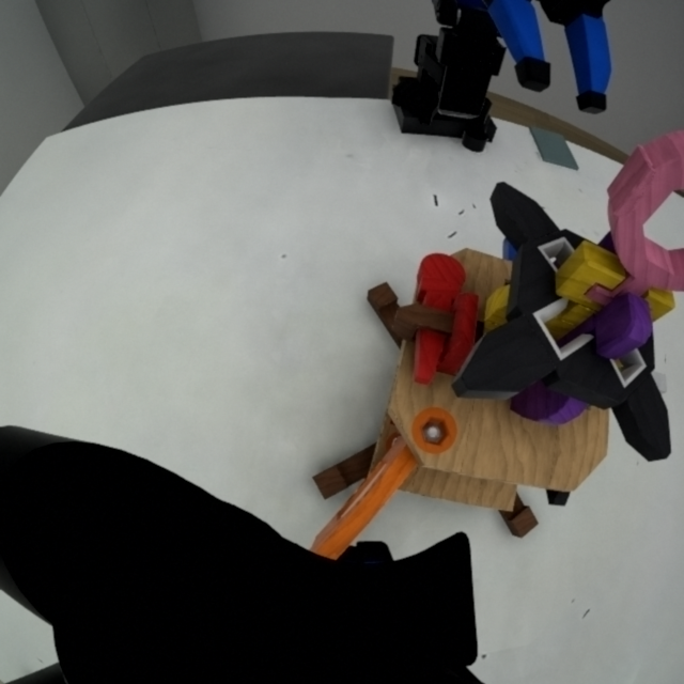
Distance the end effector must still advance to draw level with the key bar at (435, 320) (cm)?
1.4 cm
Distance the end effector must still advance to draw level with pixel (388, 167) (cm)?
21.7 cm
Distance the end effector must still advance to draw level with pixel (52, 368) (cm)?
10.2 cm
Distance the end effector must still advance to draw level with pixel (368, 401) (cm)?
9.4 cm
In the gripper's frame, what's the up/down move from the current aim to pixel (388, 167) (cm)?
up 18.0 cm
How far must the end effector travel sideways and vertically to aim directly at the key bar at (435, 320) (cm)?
right 3.6 cm, up 8.4 cm
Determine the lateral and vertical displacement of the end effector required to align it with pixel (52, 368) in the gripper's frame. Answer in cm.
left 22.0 cm, up 3.1 cm
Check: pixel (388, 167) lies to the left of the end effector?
no
